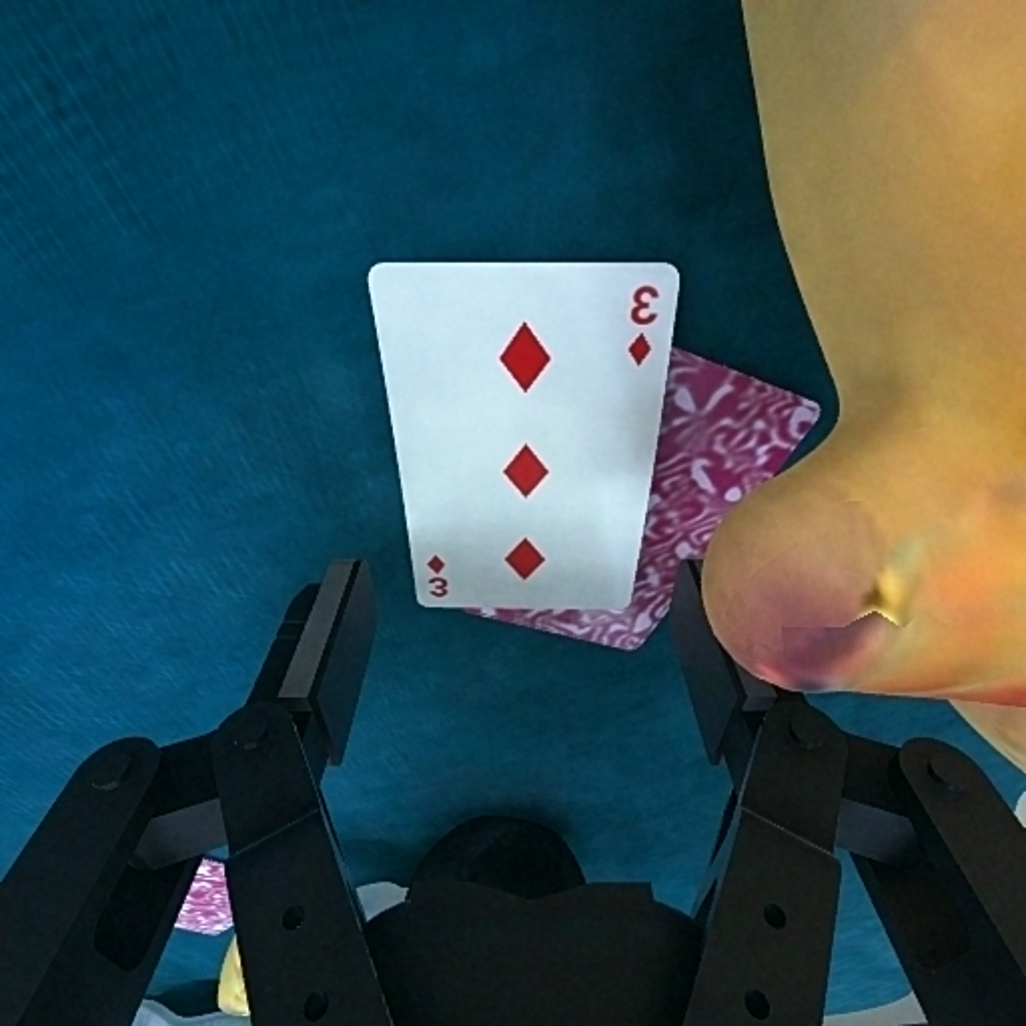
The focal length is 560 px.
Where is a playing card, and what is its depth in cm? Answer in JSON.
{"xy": [578, 357], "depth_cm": 11.0}
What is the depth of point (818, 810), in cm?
7.8
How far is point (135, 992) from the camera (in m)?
0.079
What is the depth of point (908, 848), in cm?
8.6
